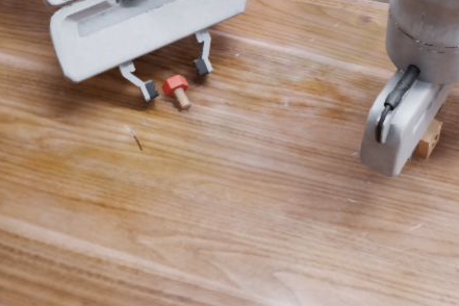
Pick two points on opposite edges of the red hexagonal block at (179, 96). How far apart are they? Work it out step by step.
True size ≈ 3.7 cm
Edges: (170, 77), (186, 109)
Size in the image = sqrt((186 - 170)^2 + (109 - 77)^2) = 36 px
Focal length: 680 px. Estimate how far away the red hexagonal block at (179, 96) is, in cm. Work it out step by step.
Distance = focal length * true size / size in the image = 680 * 3.7 / 36 = 69.9 cm
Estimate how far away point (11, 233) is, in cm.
62.0
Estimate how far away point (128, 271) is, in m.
0.60
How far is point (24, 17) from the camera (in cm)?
81.1
